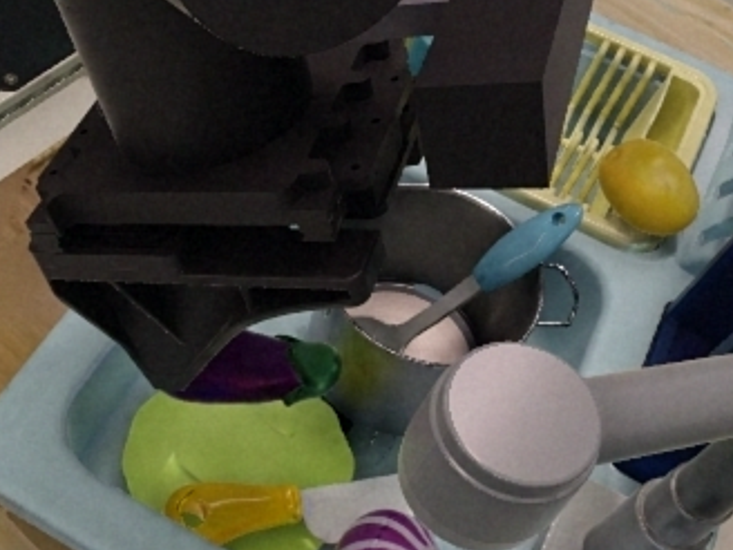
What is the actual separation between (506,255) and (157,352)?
0.170 metres

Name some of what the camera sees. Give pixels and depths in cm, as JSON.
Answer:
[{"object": "purple eggplant", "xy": [275, 372], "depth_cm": 34.6}, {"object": "spoon", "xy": [515, 244], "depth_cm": 42.3}, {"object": "yellow toy food", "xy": [638, 179], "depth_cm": 44.4}, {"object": "yellow dish rack", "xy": [669, 112], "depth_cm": 53.6}]

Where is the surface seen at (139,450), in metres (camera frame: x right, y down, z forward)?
(-0.099, 0.077, 0.410)

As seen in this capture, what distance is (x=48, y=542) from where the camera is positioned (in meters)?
0.410

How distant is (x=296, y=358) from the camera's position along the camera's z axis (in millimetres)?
350

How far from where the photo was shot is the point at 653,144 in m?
0.455

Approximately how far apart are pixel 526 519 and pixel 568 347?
273 millimetres

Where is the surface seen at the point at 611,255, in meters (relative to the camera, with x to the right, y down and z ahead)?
(0.110, -0.008, 0.453)

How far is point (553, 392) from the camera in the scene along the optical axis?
19.5cm

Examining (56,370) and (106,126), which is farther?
(56,370)

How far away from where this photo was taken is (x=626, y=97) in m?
0.545

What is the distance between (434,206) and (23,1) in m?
0.310

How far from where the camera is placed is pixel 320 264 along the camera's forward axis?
249mm

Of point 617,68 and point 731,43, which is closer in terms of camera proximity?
point 617,68

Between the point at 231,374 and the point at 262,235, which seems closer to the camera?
the point at 262,235

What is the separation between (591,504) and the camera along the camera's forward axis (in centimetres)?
36.6

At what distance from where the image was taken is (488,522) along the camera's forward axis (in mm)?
192

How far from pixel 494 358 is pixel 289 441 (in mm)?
248
